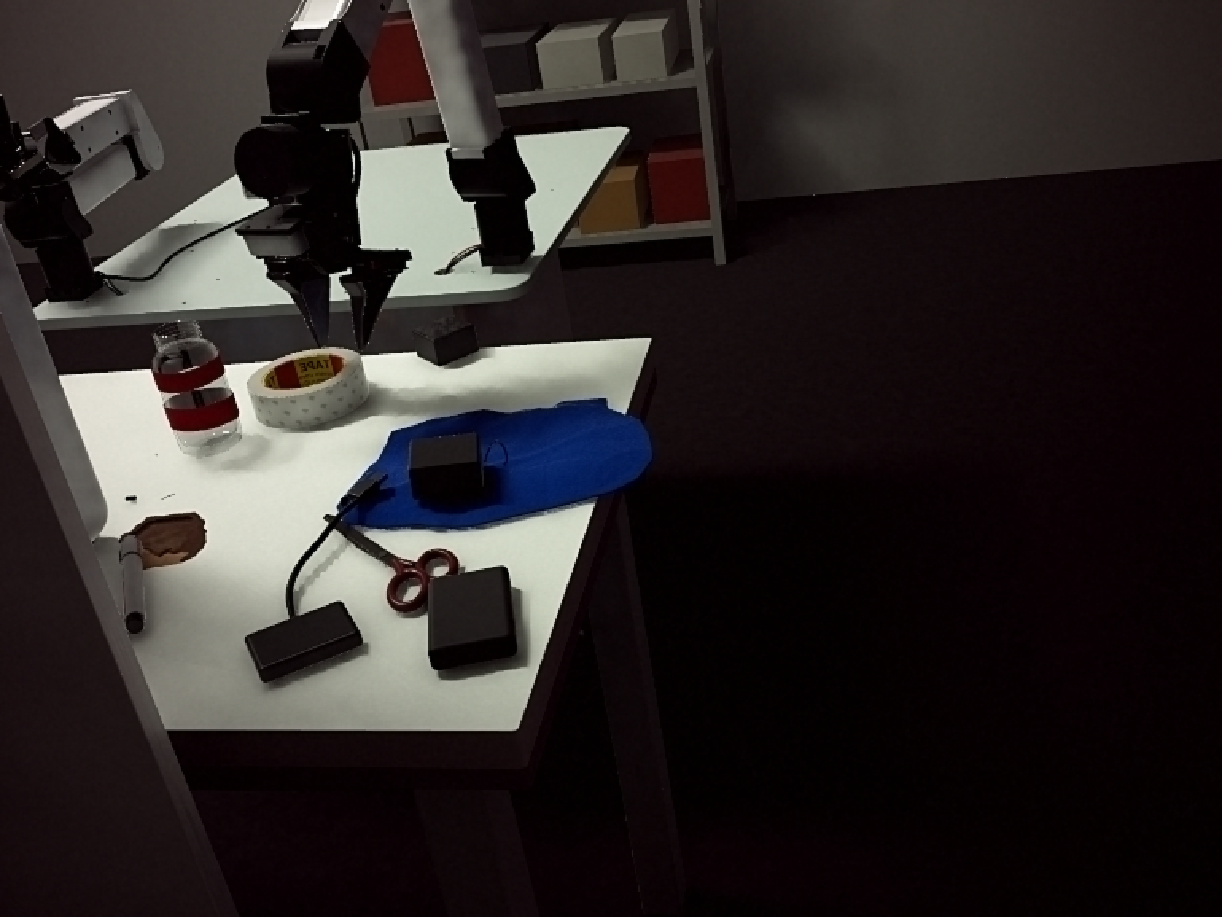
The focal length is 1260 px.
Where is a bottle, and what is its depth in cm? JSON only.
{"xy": [214, 425], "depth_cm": 117.1}
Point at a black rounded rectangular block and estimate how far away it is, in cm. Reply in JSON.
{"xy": [459, 639], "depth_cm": 83.7}
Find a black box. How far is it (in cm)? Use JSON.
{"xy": [436, 343], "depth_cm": 128.7}
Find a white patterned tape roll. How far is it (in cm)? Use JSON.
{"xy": [306, 395], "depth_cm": 120.1}
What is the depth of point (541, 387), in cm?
122.0
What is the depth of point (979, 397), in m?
2.69
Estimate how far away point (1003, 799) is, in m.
1.67
